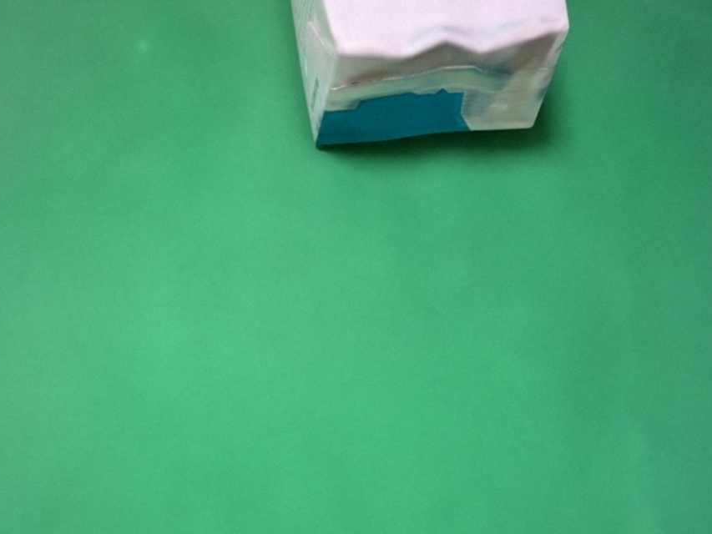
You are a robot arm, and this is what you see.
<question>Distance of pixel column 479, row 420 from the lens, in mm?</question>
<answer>243 mm.</answer>
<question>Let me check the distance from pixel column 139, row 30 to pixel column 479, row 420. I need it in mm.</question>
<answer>131 mm.</answer>
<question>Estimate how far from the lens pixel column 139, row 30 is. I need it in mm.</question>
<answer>258 mm.</answer>
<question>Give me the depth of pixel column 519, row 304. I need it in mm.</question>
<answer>258 mm.</answer>
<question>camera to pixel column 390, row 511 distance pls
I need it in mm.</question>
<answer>229 mm.</answer>
